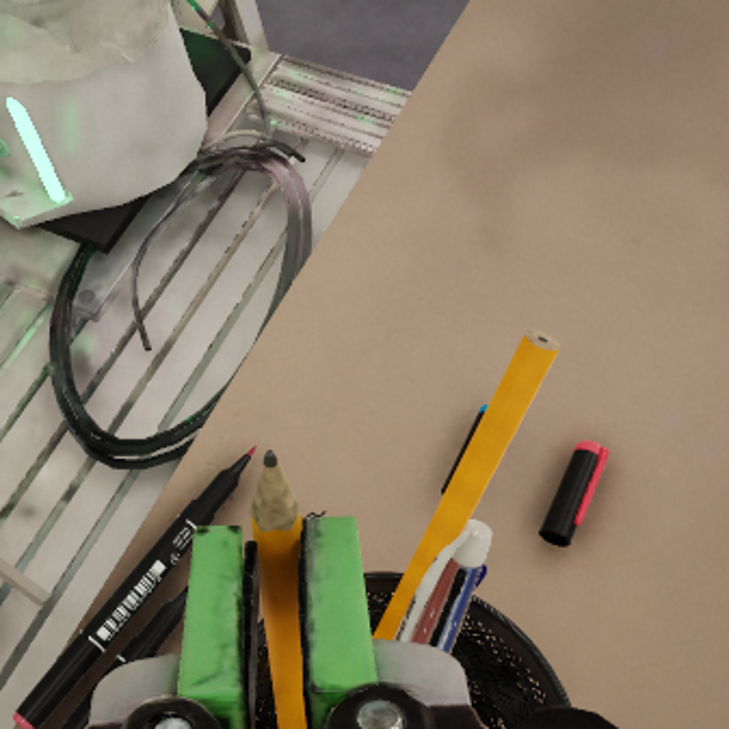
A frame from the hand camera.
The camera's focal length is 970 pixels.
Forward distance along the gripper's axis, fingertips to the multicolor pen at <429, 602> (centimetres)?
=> 5.5 cm
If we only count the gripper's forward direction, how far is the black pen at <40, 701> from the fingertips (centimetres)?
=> 10.9 cm
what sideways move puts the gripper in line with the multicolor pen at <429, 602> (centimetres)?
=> 3.6 cm right
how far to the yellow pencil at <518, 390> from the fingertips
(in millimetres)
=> 68 mm
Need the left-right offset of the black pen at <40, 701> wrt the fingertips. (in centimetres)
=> 7.2 cm left
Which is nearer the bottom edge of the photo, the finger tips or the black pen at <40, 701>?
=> the black pen at <40, 701>
